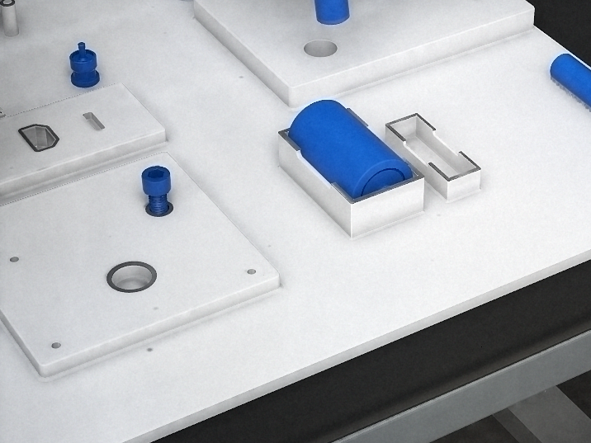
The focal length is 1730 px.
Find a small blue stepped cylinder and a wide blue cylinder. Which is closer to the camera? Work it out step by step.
Small blue stepped cylinder: at (80, 60), depth ≈ 86.8 cm
Wide blue cylinder: at (361, 176), depth ≈ 76.8 cm
Compare the depths: 76.8 < 86.8
Answer: wide blue cylinder
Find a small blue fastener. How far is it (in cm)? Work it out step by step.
Location: (156, 182)
Endpoints: (155, 165), (159, 214)
Size in pixels = √((159 − 155)² + (214 − 165)²) = 49 px
Real size ≈ 2.2 cm
Distance = focal length × real size / size in pixels = 1730 × 2.2 / 49 = 77.7 cm
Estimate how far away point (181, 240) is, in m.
0.76
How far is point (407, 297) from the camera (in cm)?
74.7
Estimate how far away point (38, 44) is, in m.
0.91
